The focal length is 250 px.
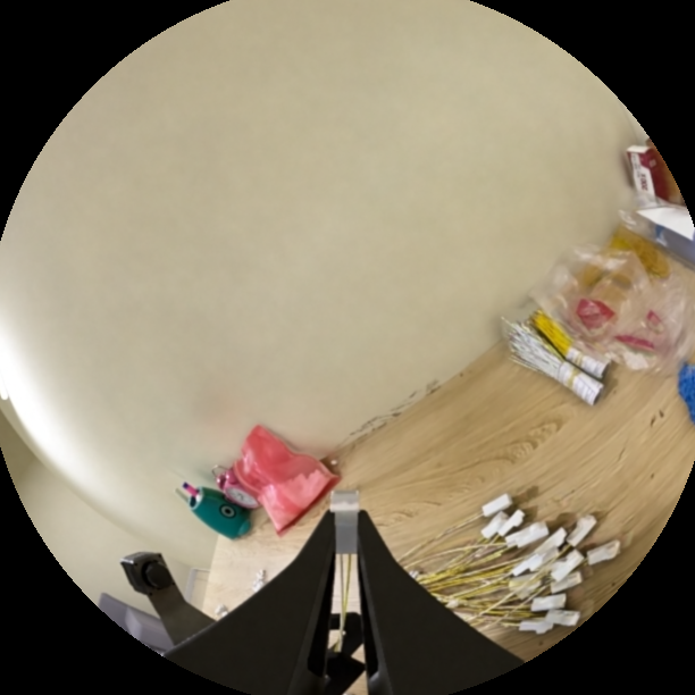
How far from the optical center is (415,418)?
1.086 feet

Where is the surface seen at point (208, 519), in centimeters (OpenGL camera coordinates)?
(-27.6, -34.2, -36.2)

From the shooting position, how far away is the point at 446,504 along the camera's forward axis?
0.208m

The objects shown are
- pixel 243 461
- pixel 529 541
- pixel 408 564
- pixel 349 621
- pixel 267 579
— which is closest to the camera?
pixel 349 621

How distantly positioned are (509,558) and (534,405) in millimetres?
155

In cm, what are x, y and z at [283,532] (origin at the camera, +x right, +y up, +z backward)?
(-10.7, -30.6, -32.9)

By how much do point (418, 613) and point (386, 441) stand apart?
32.8 centimetres

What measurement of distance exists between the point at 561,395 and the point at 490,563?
176 mm

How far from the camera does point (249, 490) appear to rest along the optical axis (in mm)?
357

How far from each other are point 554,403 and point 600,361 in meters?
0.065

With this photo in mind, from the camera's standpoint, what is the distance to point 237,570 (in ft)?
1.013

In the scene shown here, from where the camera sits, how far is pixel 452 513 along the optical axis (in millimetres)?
196

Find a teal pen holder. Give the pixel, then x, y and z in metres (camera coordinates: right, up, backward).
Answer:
[226, 516], at (-0.240, -0.335, -0.380)

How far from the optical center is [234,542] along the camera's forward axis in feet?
1.253

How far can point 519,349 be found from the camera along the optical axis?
9.86 inches

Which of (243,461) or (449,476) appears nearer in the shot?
(449,476)

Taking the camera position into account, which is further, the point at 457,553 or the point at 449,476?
the point at 449,476

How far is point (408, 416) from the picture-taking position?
34.4 centimetres
